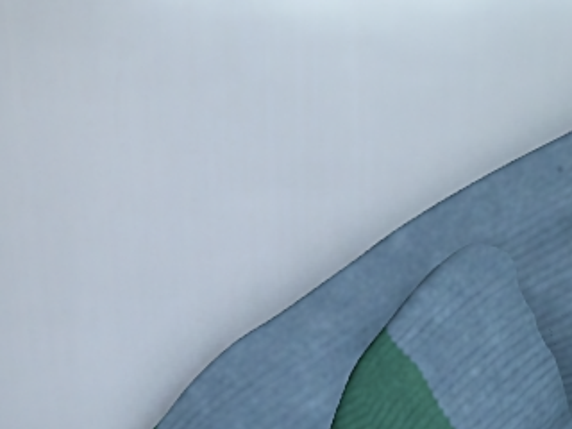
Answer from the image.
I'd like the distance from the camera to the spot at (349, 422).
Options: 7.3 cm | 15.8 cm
7.3 cm
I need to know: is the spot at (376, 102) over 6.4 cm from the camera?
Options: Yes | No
Yes
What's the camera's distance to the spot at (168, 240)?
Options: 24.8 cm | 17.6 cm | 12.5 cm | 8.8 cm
8.8 cm
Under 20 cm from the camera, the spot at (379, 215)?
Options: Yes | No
Yes
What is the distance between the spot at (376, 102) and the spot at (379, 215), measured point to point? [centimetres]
1.7 cm.
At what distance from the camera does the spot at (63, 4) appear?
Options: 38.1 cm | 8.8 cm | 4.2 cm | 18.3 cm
8.8 cm
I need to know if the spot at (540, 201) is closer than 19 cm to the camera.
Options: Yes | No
Yes
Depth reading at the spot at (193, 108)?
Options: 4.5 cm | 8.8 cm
8.8 cm
